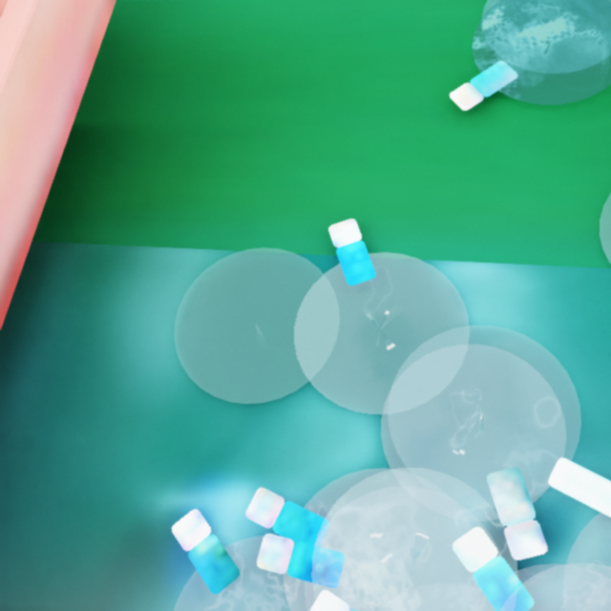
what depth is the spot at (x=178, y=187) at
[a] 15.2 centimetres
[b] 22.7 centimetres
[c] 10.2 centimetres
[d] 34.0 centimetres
b
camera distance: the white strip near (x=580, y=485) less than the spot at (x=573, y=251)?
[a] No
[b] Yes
b
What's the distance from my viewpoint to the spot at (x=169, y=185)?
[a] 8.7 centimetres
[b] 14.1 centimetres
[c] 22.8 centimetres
c
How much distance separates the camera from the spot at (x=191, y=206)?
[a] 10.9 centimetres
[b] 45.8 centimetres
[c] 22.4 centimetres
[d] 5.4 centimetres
c
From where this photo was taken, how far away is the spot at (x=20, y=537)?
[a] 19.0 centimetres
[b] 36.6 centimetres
a
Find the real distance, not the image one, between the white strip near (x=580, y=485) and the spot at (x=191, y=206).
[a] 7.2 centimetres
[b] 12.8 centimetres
b
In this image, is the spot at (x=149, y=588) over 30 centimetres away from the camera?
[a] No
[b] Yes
a
